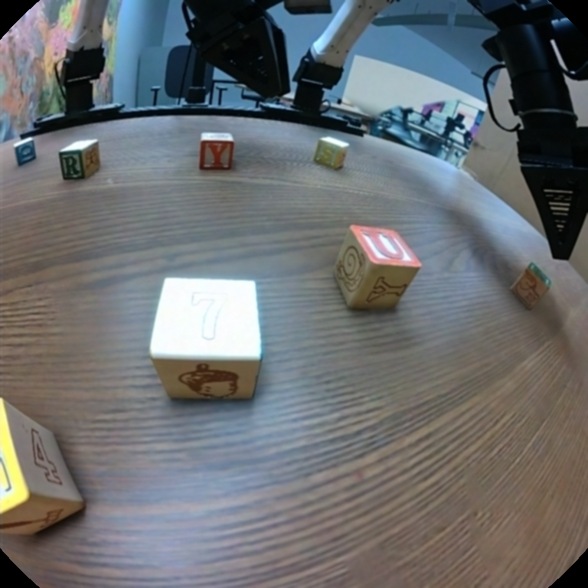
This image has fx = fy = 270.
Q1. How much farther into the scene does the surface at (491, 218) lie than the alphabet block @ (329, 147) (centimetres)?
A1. 9 centimetres, approximately.

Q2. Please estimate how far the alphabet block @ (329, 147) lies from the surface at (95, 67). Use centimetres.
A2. They're about 49 centimetres apart.

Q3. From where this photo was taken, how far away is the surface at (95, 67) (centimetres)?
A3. 27 centimetres or so.

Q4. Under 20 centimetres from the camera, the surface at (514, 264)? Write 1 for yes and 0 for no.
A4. 0

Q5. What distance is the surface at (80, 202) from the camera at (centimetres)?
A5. Estimated at 15 centimetres.

